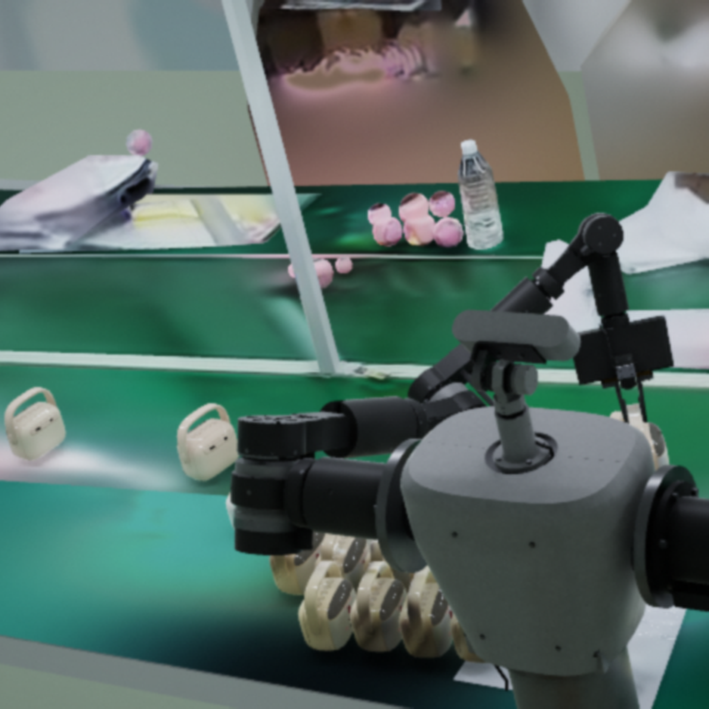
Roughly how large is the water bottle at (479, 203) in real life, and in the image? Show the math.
Actual span: about 22.6 cm
Edge pixels: (470, 140), (486, 248)
Apparent span = sqrt((486 - 470)^2 + (248 - 140)^2) = 109 px
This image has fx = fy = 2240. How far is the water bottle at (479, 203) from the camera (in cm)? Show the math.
Distance from the camera = focal length * actual span / apparent span = 2240 * 22.6 / 109 = 464.4 cm
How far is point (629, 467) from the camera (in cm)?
270.3
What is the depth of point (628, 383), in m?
3.329
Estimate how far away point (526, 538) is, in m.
2.704
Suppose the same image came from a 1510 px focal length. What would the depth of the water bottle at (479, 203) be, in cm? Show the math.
Distance from the camera = focal length * actual span / apparent span = 1510 * 22.6 / 109 = 313.1 cm
